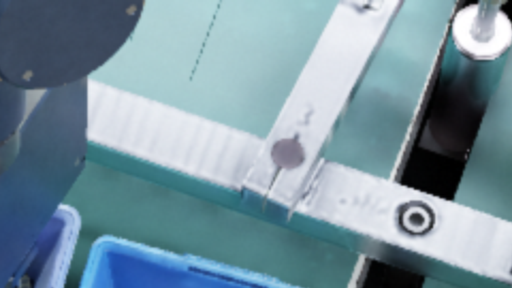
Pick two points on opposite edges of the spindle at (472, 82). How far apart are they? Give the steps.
Physical size ≈ 2.7 cm
Opposite edges: (439, 73), (496, 89)
Apparent size = √((496 - 439)² + (89 - 73)²) = 59 px
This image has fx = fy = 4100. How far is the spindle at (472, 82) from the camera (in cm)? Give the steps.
Depth = focal length · physical size / apparent size = 4100 · 2.7 / 59 = 187.6 cm
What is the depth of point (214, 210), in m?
1.851
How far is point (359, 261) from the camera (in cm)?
184.8
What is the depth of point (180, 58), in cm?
187.3
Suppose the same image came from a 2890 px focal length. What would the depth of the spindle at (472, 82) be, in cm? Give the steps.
Depth = focal length · physical size / apparent size = 2890 · 2.7 / 59 = 132.3 cm
